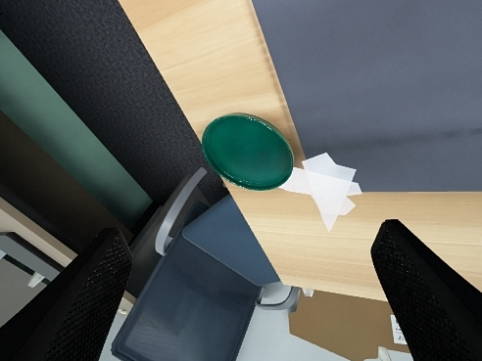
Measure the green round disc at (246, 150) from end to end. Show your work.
Real size ≈ 8.8 cm
Edges: (204, 129), (291, 173)
Size in the image = √((291 − 204)² + (173 − 129)²) = 97 px
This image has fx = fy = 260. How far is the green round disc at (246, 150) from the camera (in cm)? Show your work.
Distance from the camera = focal length × real size / size in the image = 260 × 8.8 / 97 = 23.6 cm
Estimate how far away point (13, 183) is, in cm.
117.3
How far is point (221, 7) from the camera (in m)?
0.16
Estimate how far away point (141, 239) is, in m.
1.20
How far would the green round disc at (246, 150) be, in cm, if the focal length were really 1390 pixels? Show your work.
Distance from the camera = focal length × real size / size in the image = 1390 × 8.8 / 97 = 126.1 cm
